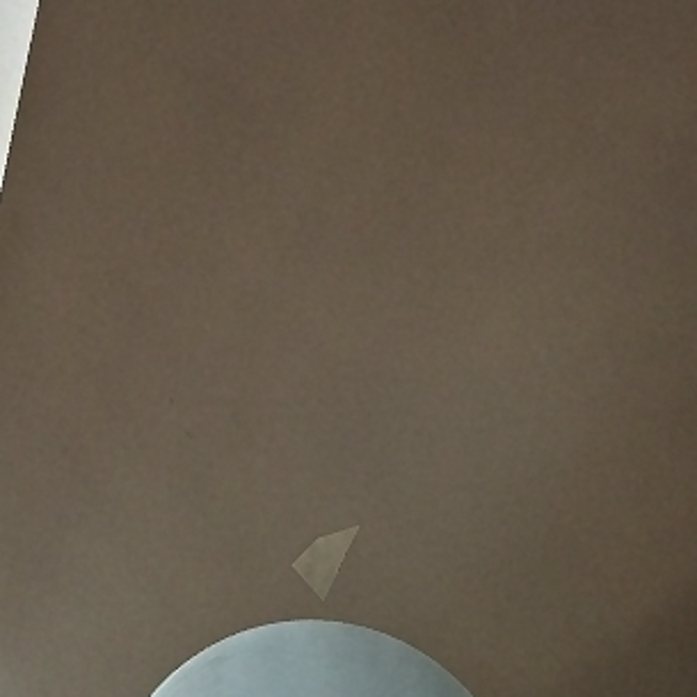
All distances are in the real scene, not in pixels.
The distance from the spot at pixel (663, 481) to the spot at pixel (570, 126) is 12.2 centimetres.
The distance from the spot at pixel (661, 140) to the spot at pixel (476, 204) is 6.7 centimetres.
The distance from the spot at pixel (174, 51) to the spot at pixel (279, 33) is 6.4 centimetres.
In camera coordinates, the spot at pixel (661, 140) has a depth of 28.6 centimetres.
